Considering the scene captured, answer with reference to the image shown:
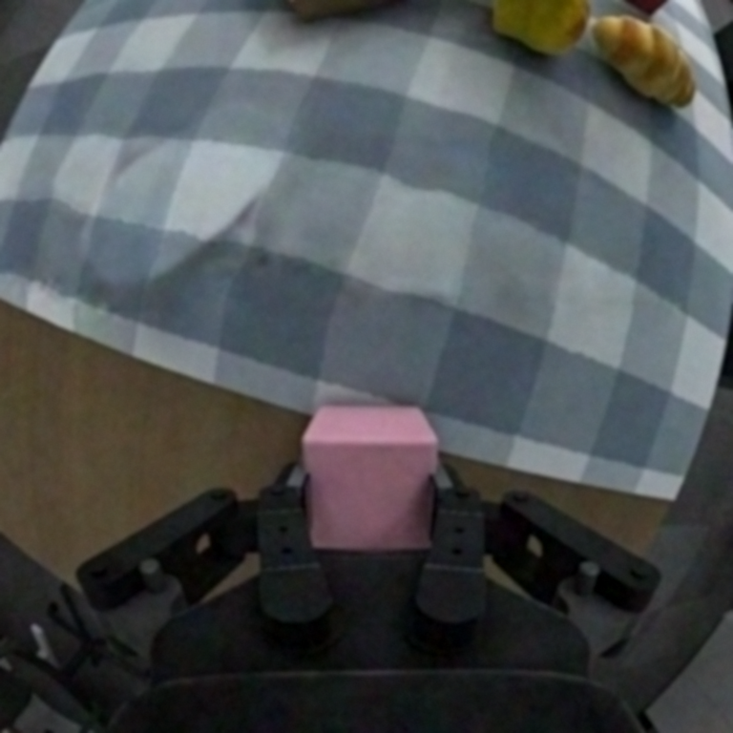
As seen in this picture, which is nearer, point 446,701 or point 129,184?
point 446,701

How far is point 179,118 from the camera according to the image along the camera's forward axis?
0.506 ft

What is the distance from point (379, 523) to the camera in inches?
5.06

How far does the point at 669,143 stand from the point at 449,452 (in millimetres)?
265

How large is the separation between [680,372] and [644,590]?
0.20 meters

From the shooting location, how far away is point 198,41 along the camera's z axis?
14.6cm

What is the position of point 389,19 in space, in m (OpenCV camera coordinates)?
(0.014, -0.210, 0.147)

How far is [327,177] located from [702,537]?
2.00 metres

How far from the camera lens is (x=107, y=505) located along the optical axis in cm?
18.3

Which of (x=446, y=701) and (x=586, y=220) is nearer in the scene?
(x=446, y=701)

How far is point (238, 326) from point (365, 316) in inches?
2.47

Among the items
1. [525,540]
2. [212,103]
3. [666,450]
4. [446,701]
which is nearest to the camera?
[446,701]

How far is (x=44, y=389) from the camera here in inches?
6.82

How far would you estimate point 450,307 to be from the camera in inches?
6.67

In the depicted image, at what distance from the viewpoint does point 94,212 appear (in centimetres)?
16.0

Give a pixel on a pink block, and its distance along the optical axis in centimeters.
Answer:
(364, 490), 12.7 centimeters

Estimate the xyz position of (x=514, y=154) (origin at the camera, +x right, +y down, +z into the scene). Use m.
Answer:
(0.080, -0.114, 0.159)

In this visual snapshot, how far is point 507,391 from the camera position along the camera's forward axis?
0.17m
